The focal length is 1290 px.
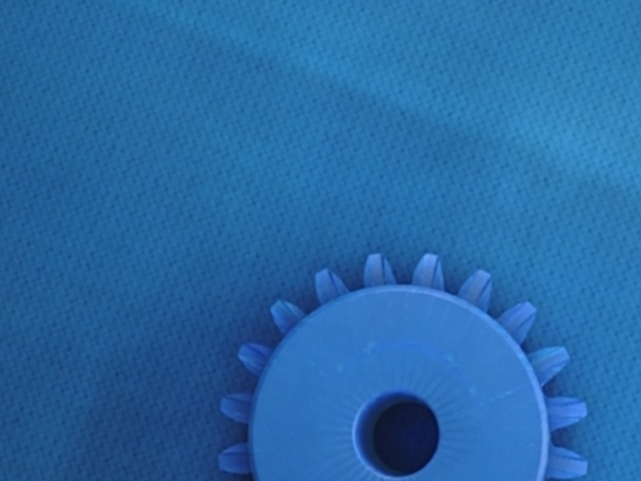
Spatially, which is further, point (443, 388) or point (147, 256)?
point (147, 256)

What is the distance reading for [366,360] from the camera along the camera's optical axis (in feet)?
0.709

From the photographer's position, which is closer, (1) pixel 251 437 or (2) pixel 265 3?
(1) pixel 251 437

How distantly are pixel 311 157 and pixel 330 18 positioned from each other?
3.1cm

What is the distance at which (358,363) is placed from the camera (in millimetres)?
216

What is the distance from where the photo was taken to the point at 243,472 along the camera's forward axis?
23.0 cm

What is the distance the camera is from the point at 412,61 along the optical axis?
271 mm

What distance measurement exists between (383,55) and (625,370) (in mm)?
82

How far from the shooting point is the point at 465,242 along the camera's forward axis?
26.4 centimetres

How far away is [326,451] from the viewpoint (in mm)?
214

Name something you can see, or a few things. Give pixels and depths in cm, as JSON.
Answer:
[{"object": "blue gear", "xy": [379, 324], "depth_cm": 21.7}]

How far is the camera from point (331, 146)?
270mm

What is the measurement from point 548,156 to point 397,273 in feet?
0.130

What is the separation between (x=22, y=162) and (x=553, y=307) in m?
0.116

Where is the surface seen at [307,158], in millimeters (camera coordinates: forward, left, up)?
(271, 3, 17)

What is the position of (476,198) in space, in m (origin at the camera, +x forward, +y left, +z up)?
(0.265, -0.032, 0.009)

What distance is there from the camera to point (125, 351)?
0.268 m
